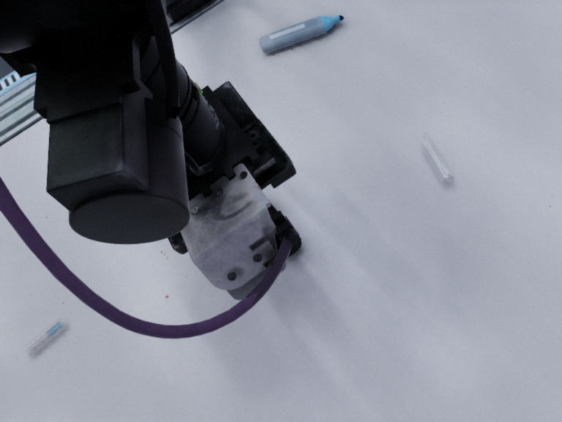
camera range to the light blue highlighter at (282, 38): 60 cm
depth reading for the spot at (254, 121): 37 cm
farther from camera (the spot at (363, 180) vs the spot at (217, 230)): The spot at (363, 180)
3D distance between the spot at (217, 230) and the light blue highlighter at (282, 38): 37 cm
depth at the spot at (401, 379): 38 cm
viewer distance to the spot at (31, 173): 61 cm
